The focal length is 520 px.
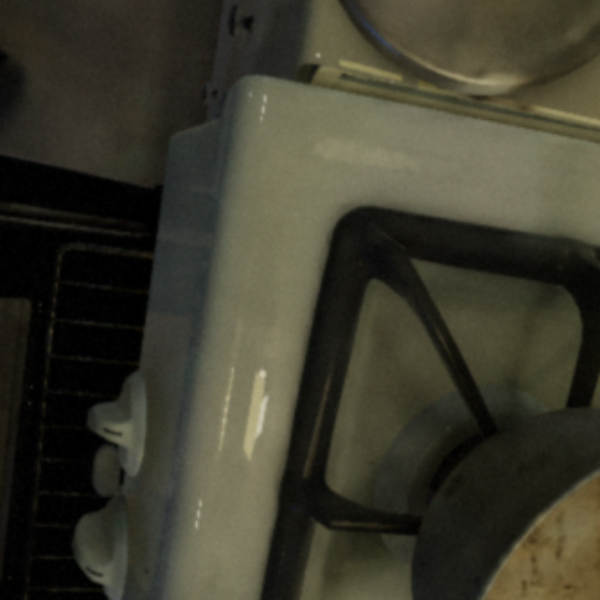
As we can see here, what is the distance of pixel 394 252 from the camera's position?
208 millimetres

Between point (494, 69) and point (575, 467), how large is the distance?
152 millimetres

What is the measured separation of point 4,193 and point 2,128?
1.635 ft

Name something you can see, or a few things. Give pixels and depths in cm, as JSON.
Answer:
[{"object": "burner grate", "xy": [358, 250], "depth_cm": 22.5}, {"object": "stove knob", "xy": [90, 548], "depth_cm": 27.4}]

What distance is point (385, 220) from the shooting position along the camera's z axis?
0.228 m

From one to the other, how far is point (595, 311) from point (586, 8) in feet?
0.402

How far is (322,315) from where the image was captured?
0.229m

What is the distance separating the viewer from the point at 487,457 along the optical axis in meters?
0.217

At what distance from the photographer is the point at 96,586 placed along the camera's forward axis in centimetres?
76.6

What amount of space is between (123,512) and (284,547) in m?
0.099

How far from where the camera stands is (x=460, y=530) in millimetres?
199

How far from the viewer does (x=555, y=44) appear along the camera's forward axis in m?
0.224

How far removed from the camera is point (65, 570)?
710 millimetres

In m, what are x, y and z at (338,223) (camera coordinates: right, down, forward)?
(0.014, -0.032, 0.228)

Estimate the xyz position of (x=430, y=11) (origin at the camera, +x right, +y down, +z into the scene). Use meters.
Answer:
(0.047, -0.109, 0.207)
